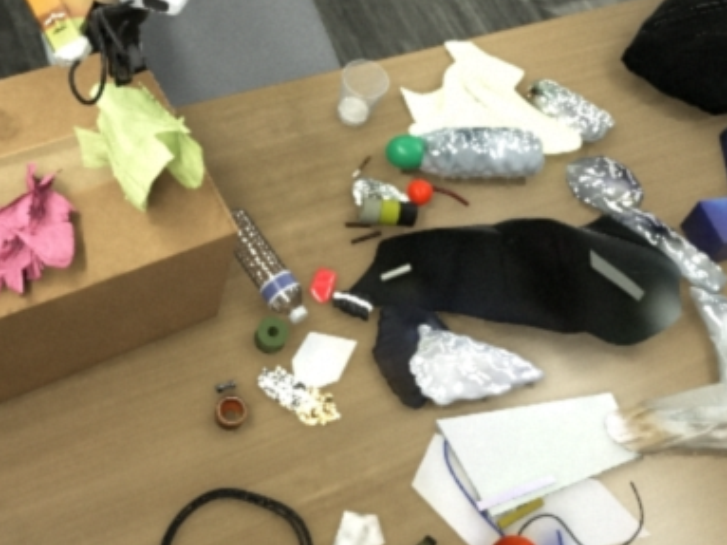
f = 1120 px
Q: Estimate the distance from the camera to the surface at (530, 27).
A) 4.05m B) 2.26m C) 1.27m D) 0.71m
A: B) 2.26m
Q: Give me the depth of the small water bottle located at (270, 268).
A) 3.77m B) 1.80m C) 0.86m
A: B) 1.80m
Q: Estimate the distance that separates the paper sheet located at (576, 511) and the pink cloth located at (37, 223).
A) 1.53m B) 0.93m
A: B) 0.93m
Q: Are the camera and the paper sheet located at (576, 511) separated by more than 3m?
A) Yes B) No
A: B) No
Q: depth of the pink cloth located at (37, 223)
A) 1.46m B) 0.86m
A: A) 1.46m
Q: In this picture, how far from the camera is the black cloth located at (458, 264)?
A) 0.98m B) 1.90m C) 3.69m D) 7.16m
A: B) 1.90m
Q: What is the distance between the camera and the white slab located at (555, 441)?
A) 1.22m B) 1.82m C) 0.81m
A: B) 1.82m
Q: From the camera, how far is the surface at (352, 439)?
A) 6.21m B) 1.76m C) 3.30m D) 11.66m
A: B) 1.76m
